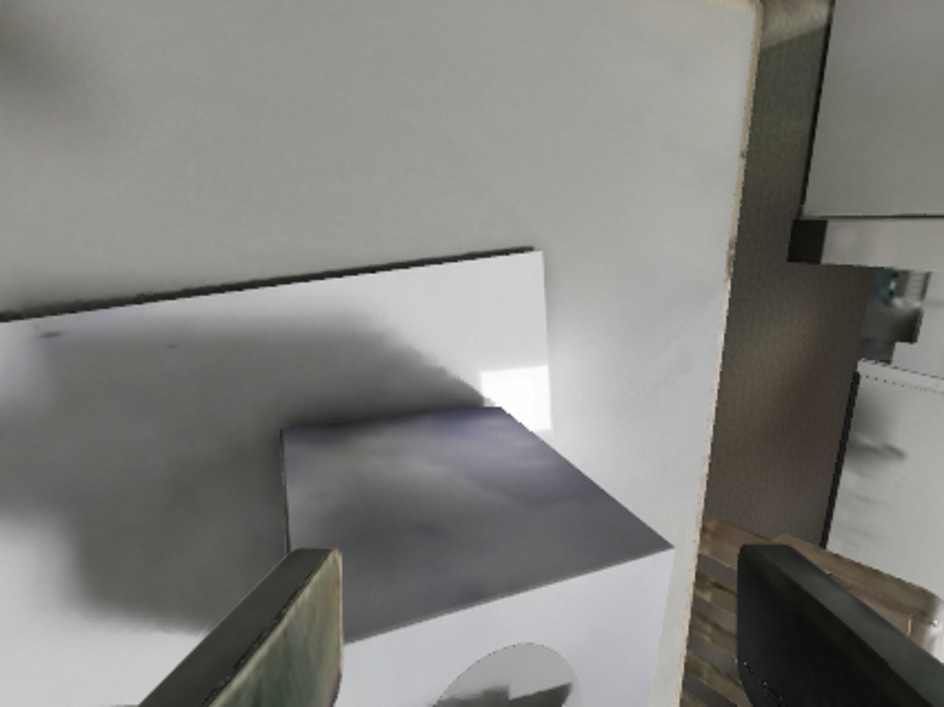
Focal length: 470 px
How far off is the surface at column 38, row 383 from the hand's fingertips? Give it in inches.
7.7 inches

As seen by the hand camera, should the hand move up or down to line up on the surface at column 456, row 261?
up

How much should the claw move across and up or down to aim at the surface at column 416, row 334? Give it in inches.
left 1.9 inches, then up 1.6 inches

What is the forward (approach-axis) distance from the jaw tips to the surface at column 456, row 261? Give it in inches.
6.3 inches

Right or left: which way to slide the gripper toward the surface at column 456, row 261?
left

